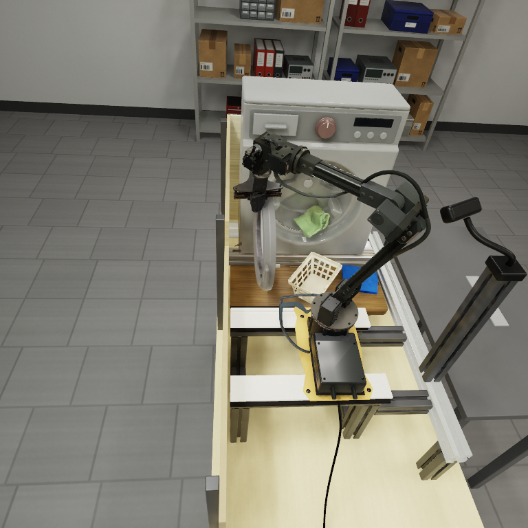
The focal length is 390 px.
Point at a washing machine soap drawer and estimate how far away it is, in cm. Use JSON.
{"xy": [287, 127], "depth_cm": 87.7}
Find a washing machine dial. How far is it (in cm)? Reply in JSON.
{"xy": [328, 127], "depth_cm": 86.8}
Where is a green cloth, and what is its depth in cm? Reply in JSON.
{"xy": [311, 220], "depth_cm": 113.7}
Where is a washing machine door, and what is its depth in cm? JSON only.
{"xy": [267, 241], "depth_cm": 79.6}
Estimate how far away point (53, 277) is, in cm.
220.0
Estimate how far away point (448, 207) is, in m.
0.623
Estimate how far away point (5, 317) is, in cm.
198.2
